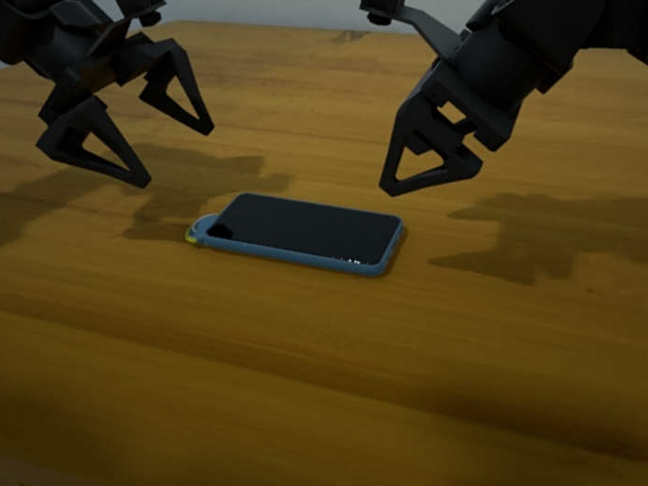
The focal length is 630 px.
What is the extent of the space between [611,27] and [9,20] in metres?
0.44

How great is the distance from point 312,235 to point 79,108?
8.21 inches

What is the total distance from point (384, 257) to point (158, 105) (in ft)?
0.88

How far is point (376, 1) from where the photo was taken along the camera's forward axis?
412 mm

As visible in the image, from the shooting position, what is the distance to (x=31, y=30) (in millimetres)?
509

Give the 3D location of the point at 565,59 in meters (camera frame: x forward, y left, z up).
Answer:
(0.362, -0.143, 0.108)

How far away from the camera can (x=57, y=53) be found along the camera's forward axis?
0.52 meters

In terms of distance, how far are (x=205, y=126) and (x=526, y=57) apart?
0.32 m

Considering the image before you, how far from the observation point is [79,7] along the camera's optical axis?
0.53 meters

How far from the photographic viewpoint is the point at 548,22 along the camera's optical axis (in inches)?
13.93

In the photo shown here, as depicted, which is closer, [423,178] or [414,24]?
[414,24]

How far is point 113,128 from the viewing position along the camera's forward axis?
0.50 metres

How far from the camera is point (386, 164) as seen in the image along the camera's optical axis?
0.45 meters

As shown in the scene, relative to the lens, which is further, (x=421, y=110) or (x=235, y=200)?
(x=235, y=200)

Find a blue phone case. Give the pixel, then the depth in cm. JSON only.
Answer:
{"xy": [192, 231], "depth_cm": 57.5}

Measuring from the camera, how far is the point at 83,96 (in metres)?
0.55

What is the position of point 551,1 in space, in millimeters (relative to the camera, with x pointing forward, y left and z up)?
(347, -130, 138)

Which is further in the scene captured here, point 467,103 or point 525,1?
point 467,103
